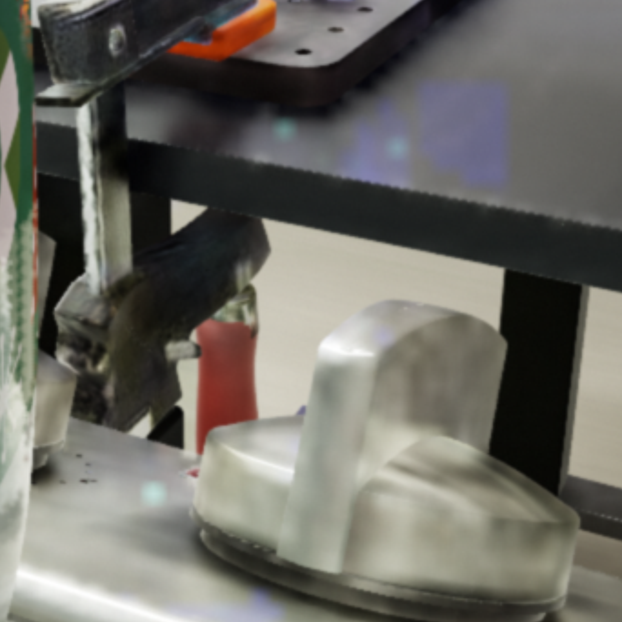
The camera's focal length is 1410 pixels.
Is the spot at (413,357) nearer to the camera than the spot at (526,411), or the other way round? The spot at (413,357) is in front.
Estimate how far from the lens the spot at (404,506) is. The spot at (404,506) sits about 17.0 cm away.
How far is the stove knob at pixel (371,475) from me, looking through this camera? I'd say 17.4 cm.
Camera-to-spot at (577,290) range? I'd say 150.5 cm.
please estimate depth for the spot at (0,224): The spot at (0,224) sits about 9.1 cm away.
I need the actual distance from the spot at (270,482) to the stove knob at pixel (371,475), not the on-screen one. 1.3 cm
